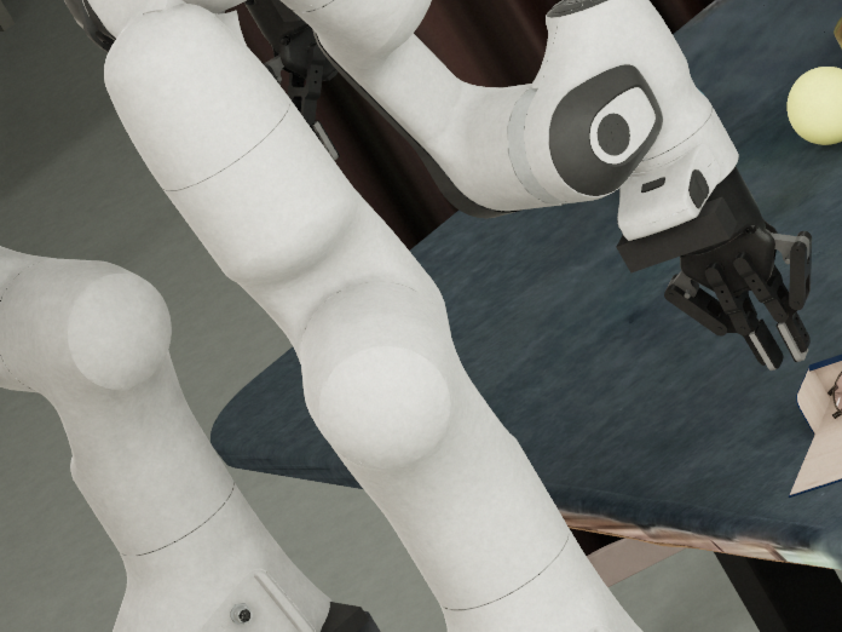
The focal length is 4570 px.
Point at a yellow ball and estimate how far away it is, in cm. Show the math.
Position in the image: (815, 107)
Edges: (826, 66), (826, 144)
Span in pixels = 144 − 66 = 78 px
Physical span ≈ 7.2 cm
Depth = focal length × physical span ÷ span in pixels = 4570 × 7.2 ÷ 78 = 421.8 cm
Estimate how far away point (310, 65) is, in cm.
382.8
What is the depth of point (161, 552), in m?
3.727
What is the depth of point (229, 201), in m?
3.197
